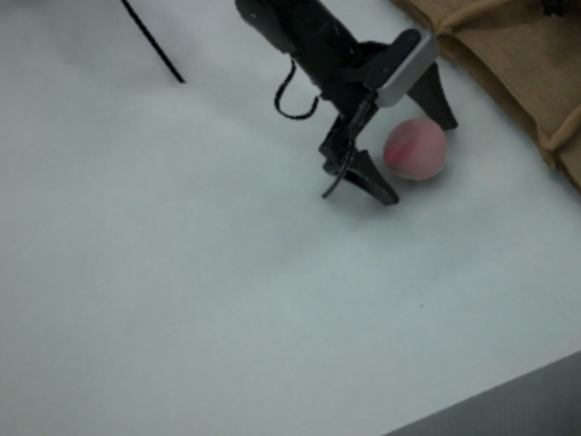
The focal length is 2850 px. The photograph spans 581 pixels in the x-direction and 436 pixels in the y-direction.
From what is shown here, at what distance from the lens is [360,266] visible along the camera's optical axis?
9.009 ft

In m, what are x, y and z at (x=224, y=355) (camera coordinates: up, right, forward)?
(-0.130, -0.063, 2.696)

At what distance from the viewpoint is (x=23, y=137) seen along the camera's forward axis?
284.5 cm

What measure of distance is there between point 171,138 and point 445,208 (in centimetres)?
28.4

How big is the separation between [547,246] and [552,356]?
0.124 m

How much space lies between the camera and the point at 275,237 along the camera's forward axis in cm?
276.8

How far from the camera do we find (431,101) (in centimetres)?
279.7

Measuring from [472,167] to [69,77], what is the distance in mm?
421

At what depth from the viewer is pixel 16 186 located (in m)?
2.812

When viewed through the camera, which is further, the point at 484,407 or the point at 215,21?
the point at 215,21

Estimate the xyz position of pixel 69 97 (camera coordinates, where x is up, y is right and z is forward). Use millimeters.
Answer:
(121, -223, 2869)

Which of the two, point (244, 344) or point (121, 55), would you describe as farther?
point (121, 55)

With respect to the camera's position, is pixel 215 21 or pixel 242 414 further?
pixel 215 21

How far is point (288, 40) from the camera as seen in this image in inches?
106.35

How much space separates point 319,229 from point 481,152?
18.2cm

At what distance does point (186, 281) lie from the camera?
274.3 cm

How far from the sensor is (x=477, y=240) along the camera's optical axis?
9.046 feet
